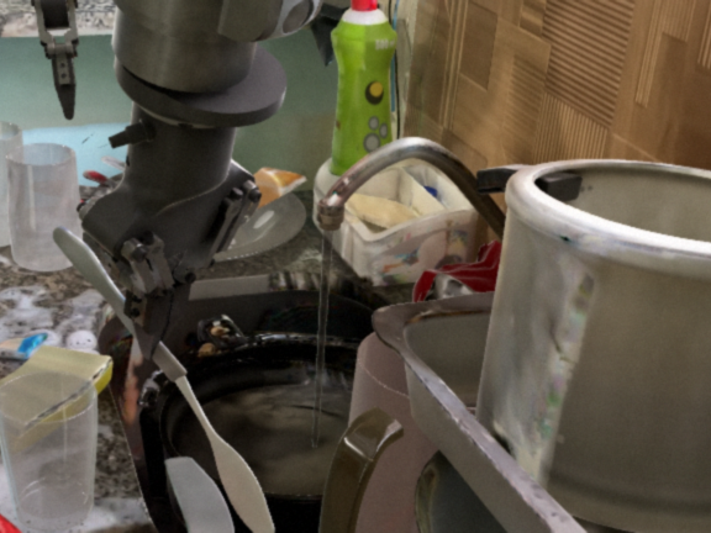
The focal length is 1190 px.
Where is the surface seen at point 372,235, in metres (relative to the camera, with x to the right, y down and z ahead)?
(0.017, -0.031, 1.185)

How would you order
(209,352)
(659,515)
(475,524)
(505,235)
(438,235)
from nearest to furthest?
(659,515) → (505,235) → (475,524) → (209,352) → (438,235)

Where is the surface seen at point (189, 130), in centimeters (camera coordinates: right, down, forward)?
(-7.4, -6.0, 52.5)

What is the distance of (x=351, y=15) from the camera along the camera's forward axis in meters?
1.246

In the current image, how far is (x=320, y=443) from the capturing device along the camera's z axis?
1045 mm

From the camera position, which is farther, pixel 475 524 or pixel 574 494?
pixel 475 524

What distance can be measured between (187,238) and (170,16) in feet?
0.489

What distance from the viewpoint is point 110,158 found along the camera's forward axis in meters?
1.325

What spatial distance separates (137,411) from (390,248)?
30.3 cm

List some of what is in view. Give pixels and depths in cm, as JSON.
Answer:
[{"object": "long utensil", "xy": [243, 504], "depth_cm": 62.0}, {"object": "green detergent bottle", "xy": [362, 57], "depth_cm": 124.6}, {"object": "tap", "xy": [353, 177], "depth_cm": 92.0}, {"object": "translucent drinking cup", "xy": [42, 495], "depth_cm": 78.7}]

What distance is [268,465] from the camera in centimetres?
101.0

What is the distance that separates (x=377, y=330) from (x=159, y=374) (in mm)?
366

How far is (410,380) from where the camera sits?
0.766 m

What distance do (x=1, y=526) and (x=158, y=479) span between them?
0.346 m

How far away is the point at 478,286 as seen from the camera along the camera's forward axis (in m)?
1.146

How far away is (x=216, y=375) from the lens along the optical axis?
1.119 meters

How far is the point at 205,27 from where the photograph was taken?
472 mm

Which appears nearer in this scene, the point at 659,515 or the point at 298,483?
the point at 659,515
